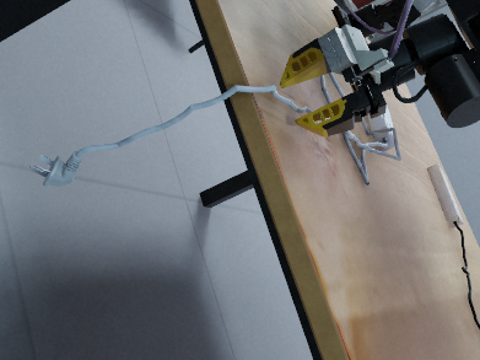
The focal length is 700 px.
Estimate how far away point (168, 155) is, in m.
2.224
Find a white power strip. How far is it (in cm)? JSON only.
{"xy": [447, 198], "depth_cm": 168.6}
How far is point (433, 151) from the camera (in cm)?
210.6
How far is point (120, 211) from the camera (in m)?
1.827
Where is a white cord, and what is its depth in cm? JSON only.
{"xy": [54, 175], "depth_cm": 76.6}
